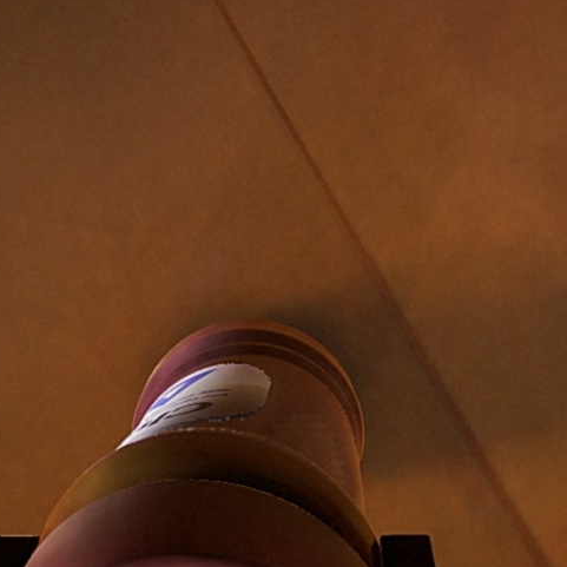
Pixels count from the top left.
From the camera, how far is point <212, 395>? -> Around 16.5 centimetres
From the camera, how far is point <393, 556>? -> Around 14.0 centimetres
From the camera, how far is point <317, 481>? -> Around 13.8 centimetres
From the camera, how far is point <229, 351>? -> Around 19.3 centimetres
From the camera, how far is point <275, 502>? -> Around 12.3 centimetres
